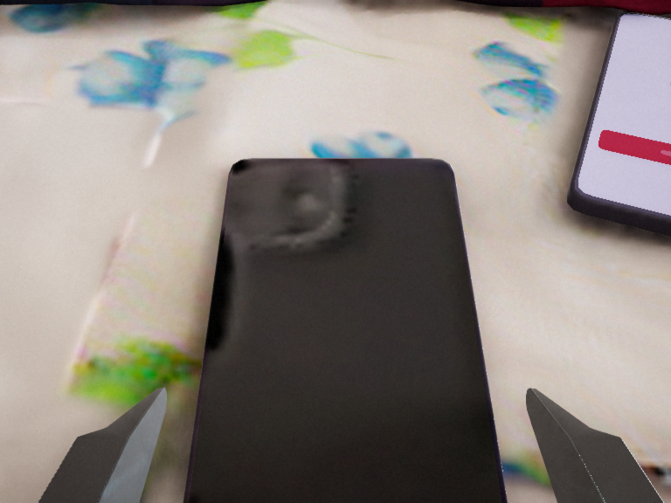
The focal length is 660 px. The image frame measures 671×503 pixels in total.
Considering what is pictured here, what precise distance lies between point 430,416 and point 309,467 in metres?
0.038

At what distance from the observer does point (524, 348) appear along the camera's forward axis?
0.225 metres

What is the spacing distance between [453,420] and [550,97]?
0.181 meters

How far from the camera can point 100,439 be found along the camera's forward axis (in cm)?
15.4

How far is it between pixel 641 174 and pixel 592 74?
0.086 meters

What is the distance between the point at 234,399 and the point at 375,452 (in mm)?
44

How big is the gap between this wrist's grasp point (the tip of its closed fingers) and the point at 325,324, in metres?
0.017

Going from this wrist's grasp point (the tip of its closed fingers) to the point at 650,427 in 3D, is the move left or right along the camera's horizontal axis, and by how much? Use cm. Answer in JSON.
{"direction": "right", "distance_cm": 9.1}

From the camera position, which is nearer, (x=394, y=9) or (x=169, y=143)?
(x=169, y=143)

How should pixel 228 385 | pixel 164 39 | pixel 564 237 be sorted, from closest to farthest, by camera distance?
pixel 228 385, pixel 564 237, pixel 164 39

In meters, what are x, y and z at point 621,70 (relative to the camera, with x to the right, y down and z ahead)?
(0.135, -0.085, 0.312)

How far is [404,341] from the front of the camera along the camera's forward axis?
20.7cm

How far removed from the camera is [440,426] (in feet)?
0.622

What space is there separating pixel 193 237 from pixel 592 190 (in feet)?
0.502

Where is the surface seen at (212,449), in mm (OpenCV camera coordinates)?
(-34, 55, 185)

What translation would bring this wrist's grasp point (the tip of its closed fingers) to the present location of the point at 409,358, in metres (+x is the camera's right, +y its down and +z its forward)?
(0.020, -0.004, 0.001)

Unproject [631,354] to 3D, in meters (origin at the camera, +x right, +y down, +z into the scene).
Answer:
(0.098, 0.034, 0.220)

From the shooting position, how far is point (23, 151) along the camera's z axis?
10.99 inches

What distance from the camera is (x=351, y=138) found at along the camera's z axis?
0.912ft

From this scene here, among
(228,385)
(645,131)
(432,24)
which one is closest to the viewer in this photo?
(228,385)

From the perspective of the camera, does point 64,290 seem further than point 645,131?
No

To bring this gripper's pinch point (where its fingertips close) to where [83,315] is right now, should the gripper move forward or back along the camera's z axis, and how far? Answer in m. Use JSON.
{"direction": "forward", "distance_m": 0.023}

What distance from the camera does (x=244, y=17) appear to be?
331 millimetres

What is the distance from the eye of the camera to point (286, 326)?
8.29 inches

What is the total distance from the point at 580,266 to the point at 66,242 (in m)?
0.194

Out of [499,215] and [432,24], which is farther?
[432,24]

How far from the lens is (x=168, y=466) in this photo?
0.647ft
